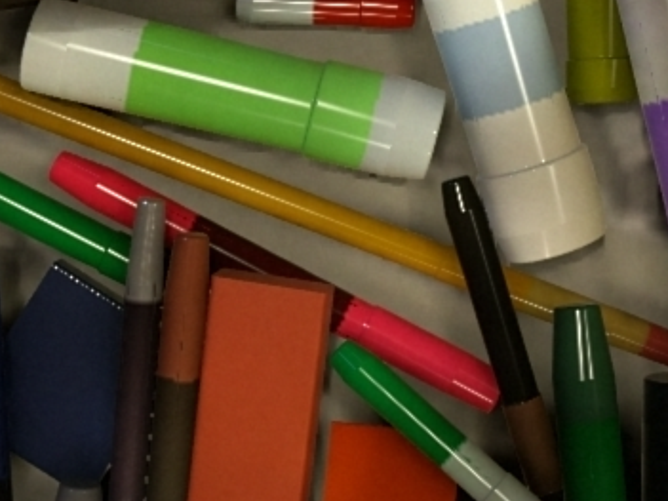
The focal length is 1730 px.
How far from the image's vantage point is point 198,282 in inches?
12.78

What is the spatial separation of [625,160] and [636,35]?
3.3 cm

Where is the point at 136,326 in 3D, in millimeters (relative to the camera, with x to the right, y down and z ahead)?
(-37, 14, 326)

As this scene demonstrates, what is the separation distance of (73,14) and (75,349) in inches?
2.51

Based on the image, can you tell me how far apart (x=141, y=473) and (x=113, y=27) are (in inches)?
3.31

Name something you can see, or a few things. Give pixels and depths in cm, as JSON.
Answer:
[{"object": "green glue stick", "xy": [107, 60], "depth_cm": 32.0}, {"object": "white glue stick", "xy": [516, 103], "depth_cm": 31.5}, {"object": "dark writing utensil", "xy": [141, 288], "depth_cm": 32.5}, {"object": "green pen", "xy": [19, 202], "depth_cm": 33.4}]

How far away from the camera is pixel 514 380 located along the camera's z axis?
0.326m

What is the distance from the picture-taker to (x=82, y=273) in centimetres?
34.0

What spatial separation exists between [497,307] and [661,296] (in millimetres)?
36

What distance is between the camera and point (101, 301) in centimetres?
33.5

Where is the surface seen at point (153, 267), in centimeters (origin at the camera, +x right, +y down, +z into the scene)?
(-3.4, 0.3, 32.5)

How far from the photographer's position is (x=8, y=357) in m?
0.337

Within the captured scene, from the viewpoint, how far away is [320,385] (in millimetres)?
330

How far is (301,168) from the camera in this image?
0.339m

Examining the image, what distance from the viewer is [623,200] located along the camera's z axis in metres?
0.336
